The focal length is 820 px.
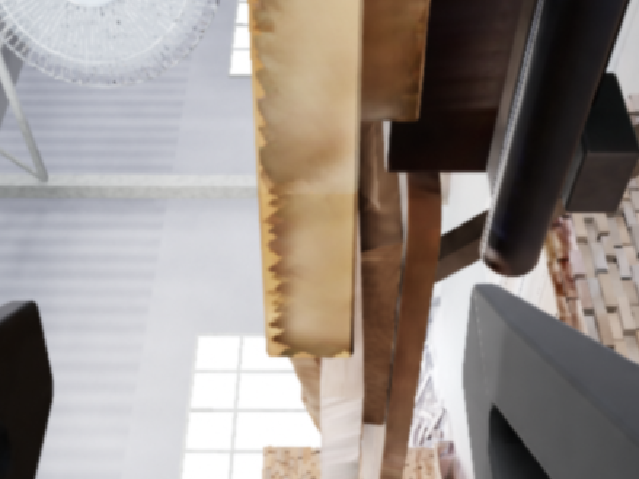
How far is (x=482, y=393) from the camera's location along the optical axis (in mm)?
89

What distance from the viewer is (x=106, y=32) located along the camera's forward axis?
1.122m

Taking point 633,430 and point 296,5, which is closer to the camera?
point 633,430

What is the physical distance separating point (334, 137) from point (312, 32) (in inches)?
0.90

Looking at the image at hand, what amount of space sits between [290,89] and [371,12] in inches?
3.35

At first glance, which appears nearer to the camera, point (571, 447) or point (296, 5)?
point (571, 447)

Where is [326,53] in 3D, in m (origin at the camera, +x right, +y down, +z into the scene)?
(0.001, -0.036, 0.161)

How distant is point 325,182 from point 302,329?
42 millimetres

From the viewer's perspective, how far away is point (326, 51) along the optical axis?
0.526 feet

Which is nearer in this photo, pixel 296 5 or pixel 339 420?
pixel 296 5

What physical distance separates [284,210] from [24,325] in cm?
9.4

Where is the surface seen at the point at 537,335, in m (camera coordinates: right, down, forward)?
(0.019, 0.008, 0.072)

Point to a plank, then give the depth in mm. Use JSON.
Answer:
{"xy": [306, 211], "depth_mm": 181}

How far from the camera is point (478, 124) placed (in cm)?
39.0

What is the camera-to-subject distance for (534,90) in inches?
12.26

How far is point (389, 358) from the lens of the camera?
520 millimetres

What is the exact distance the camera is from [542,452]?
68mm

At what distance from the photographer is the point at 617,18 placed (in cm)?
28.5
